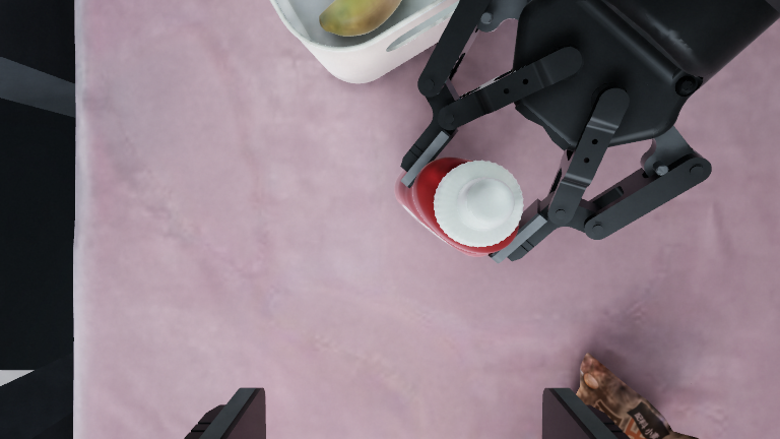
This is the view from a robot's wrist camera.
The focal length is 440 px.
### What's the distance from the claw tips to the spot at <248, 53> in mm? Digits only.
313

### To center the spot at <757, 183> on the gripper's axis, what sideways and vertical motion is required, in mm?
right by 290 / up by 80

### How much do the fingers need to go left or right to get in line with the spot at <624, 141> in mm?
right by 102

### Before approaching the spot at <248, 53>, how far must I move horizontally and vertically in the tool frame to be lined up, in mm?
left by 119 / up by 185

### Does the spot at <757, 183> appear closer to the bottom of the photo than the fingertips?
no

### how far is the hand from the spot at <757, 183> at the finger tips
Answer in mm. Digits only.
371

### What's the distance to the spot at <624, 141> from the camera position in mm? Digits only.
202

